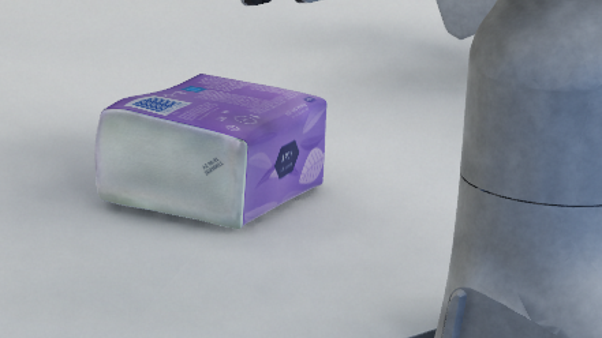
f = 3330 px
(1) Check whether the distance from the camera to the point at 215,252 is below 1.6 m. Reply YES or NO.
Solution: NO
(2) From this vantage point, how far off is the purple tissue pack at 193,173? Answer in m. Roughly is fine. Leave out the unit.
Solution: 2.1
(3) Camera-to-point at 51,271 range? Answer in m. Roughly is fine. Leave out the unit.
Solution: 2.0
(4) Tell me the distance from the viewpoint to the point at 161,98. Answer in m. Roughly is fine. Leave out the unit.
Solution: 2.2
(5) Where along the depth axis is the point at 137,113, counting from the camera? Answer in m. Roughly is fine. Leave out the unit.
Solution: 2.1
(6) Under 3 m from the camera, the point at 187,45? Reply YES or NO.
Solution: YES
